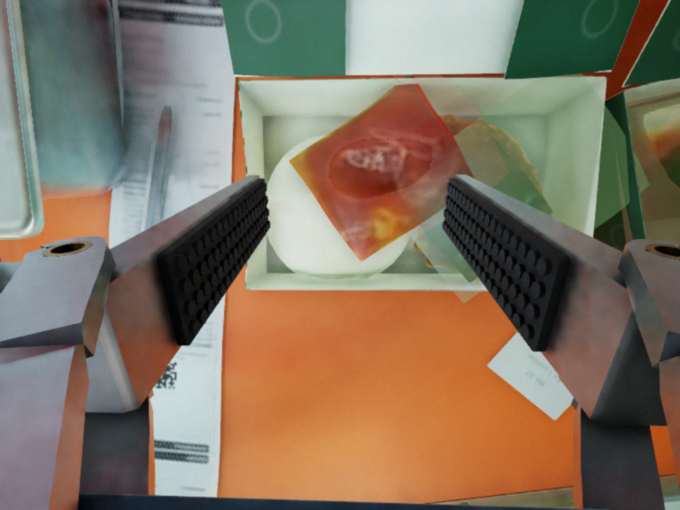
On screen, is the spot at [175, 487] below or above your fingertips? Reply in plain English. In the picture, the spot at [175, 487] is below the fingertips.
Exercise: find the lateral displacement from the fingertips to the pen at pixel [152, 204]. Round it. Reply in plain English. The lateral move that lines the hand up with the pen at pixel [152, 204] is 5 inches left.
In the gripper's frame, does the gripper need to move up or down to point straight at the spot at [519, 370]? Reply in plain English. To aim directly at the spot at [519, 370], the end effector must shift, in its own frame, down.
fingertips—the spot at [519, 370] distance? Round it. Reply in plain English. The Euclidean distance from the gripper fingertips to the spot at [519, 370] is 7 inches.
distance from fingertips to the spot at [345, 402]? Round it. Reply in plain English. The gap from the gripper tips to the spot at [345, 402] is around 6 inches.
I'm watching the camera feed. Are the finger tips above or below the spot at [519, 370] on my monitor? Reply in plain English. The finger tips appear above the spot at [519, 370] in the shot.
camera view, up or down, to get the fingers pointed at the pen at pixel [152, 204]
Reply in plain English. To be aimed dead at the pen at pixel [152, 204], I should move in my camera view down.
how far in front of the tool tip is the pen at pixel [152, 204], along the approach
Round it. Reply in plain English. The approach-axis offset between the TCP and the pen at pixel [152, 204] is 3 inches.
